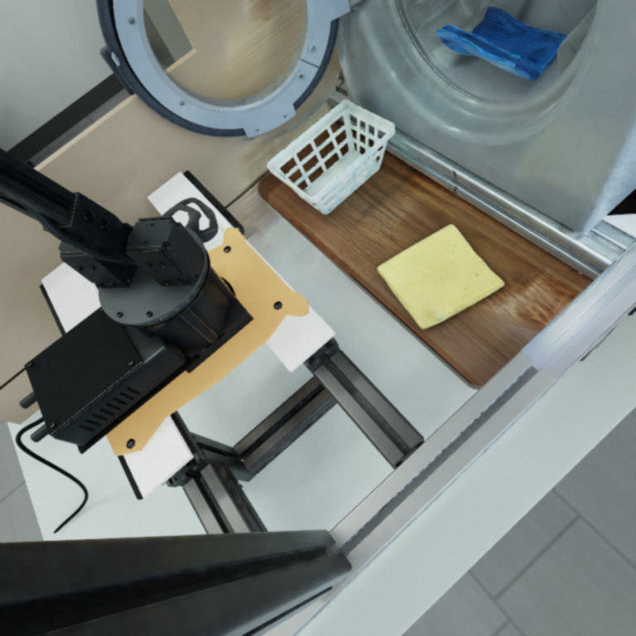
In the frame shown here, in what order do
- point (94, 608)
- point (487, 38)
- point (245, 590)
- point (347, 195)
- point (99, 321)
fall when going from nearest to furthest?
point (94, 608) < point (245, 590) < point (99, 321) < point (487, 38) < point (347, 195)

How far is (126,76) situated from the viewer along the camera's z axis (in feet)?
1.44

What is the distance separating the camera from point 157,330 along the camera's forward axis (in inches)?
14.00

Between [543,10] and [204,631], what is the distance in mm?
572

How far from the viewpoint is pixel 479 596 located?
1.04 m

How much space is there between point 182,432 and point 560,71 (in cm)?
47.2

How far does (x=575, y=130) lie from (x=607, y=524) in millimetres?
1088

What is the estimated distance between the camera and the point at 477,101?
454mm

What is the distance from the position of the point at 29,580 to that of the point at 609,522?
1310mm

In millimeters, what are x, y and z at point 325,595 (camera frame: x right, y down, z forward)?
(7, 231, 347)

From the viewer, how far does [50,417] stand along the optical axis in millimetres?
349

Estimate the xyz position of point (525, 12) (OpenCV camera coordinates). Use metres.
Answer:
(0.219, -0.323, 0.440)

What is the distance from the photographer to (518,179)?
438 mm

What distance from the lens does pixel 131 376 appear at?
13.91 inches

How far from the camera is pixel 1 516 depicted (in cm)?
149.7

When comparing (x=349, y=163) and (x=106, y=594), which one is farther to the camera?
(x=349, y=163)

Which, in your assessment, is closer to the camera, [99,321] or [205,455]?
[99,321]
